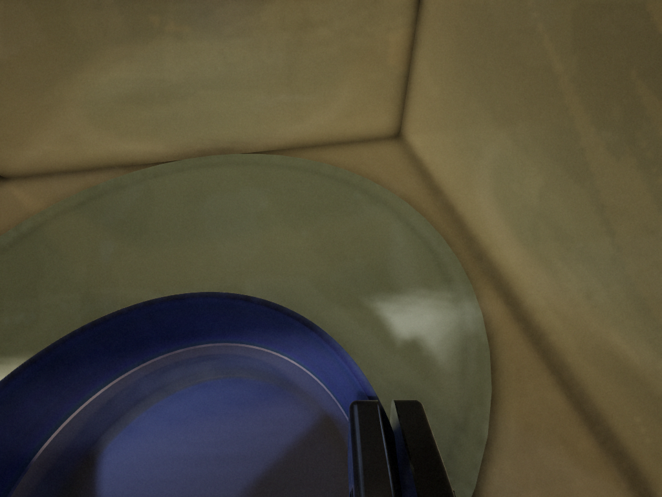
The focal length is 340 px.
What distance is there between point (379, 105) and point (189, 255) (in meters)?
0.216

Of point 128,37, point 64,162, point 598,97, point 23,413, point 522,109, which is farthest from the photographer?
point 64,162

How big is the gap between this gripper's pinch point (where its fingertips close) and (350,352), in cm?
9.2

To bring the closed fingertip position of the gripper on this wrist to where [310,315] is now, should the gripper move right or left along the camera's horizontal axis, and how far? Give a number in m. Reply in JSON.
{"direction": "left", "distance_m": 0.025}

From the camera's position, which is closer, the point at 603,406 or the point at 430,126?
the point at 603,406

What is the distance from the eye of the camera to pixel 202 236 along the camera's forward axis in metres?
0.238

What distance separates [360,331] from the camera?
0.185 metres

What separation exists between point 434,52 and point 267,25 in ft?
0.416

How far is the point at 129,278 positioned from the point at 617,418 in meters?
0.261

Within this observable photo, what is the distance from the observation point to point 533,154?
0.173 meters

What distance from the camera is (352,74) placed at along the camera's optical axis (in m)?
0.295

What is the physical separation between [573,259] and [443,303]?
6.7cm

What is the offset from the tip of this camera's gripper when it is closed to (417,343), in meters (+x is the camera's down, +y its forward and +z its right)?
(0.005, 0.094, 0.032)

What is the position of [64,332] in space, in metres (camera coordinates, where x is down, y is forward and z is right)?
(0.046, 0.186, -0.145)

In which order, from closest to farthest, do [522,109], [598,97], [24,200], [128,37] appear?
[598,97] → [522,109] → [128,37] → [24,200]

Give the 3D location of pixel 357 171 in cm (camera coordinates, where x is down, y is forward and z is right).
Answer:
(-6.8, 30.3, 2.3)

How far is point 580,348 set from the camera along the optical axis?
0.161 metres

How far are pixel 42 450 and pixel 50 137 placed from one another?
0.920 feet

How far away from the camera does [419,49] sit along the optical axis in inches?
10.92

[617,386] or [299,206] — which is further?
[299,206]

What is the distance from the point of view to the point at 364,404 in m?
0.079

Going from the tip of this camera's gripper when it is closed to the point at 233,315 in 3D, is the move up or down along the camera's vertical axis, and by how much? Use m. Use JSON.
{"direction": "up", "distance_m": 0.024}

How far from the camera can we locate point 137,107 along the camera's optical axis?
0.919 feet

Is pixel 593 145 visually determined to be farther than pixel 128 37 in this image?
No

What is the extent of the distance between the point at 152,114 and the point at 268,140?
3.86 inches

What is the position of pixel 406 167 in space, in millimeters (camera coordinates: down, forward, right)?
(-73, 307, 67)

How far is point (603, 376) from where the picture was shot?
15.1 centimetres
